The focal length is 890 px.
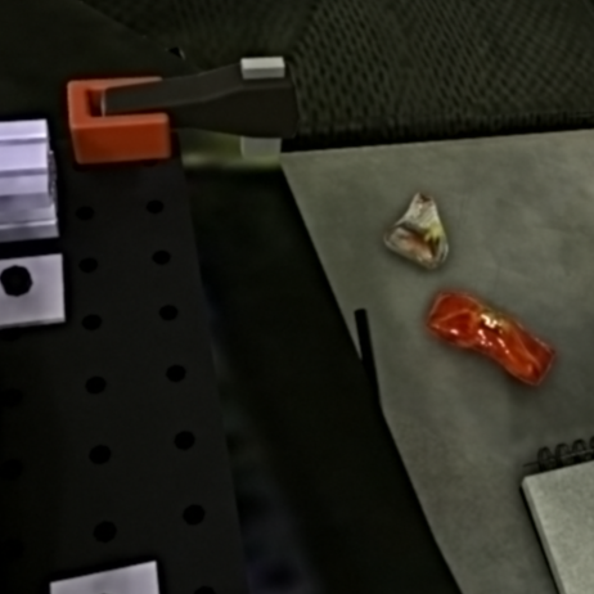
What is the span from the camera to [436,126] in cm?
96.3

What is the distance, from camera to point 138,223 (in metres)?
0.35

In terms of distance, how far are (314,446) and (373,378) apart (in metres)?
0.09

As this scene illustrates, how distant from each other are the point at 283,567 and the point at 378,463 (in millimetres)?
47

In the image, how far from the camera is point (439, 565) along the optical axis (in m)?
0.29

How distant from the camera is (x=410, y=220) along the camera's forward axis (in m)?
0.76

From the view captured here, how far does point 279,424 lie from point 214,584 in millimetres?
63

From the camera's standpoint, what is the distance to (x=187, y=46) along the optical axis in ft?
3.08

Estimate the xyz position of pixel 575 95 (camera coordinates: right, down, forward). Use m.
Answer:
(0.326, -0.236, 1.006)

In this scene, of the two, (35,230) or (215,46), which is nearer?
(35,230)

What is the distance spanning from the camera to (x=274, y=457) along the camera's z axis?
0.31 meters

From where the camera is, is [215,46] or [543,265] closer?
[543,265]

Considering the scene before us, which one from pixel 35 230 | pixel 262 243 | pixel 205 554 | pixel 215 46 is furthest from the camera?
pixel 215 46

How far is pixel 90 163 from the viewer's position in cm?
36.8

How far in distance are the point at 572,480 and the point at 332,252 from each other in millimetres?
278

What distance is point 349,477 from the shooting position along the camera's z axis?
306mm

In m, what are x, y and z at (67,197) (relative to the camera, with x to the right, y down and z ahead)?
(-0.086, -0.038, 0.357)
